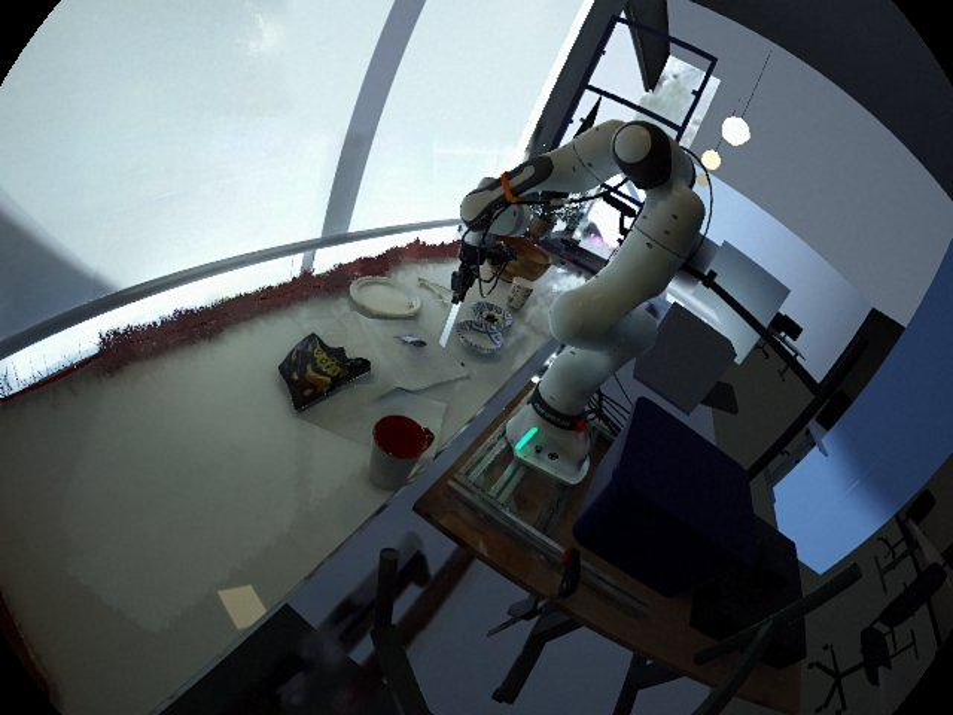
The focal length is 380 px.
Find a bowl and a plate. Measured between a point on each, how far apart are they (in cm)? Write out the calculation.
Bowl: at (471, 337), depth: about 110.5 cm
Plate: at (392, 300), depth: about 109.8 cm
Offset in the image plane: about 26.0 cm
Depth offset = 110.5 - 109.8 = 0.7 cm
Straight-line distance = sqrt(offset in the image plane^2 + depth offset^2) = sqrt(26.0^2 + 0.7^2) = 26.0 cm
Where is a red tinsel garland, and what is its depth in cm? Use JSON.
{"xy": [375, 267], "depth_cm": 118.8}
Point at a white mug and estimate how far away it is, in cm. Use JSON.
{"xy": [390, 469], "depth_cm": 56.6}
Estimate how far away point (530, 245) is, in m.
1.674
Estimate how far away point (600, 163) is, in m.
0.621
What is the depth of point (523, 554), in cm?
66.8
